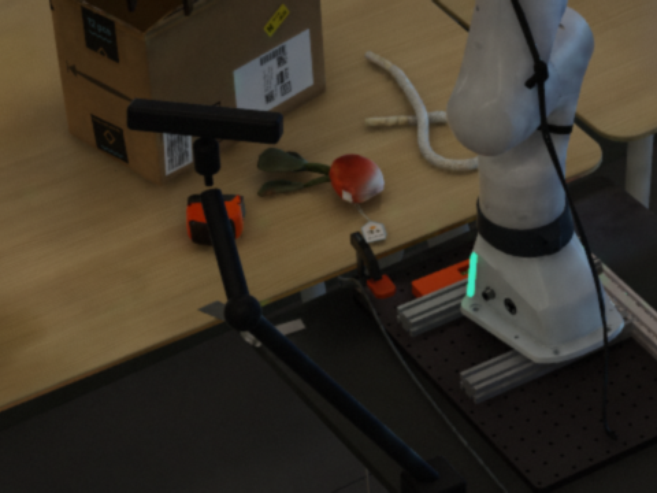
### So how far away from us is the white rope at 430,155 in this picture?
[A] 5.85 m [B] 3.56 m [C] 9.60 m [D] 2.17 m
B

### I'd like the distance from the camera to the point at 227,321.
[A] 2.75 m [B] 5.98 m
A

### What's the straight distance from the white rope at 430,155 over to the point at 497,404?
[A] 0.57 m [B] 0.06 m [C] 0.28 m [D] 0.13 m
A

